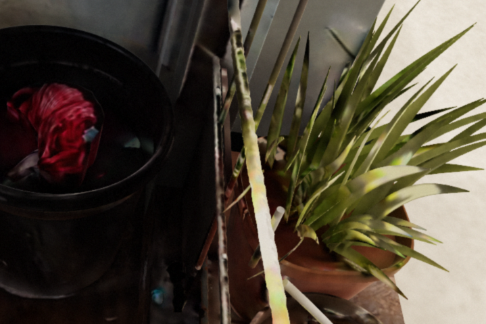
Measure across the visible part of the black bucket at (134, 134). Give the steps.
Physical size ~ 40.0 cm
Edge pixels: (6, 27), (110, 265)
Size in pixels = sqrt((110 - 6)**2 + (265 - 27)**2) = 260 px
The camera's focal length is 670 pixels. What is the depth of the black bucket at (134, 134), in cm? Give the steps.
Distance = focal length * physical size / size in pixels = 670 * 40.0 / 260 = 103.1 cm
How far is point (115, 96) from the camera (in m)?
1.089
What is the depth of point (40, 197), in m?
0.835
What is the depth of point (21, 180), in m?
0.977
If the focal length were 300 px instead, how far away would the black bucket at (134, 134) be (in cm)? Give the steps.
Distance = focal length * physical size / size in pixels = 300 * 40.0 / 260 = 46.2 cm
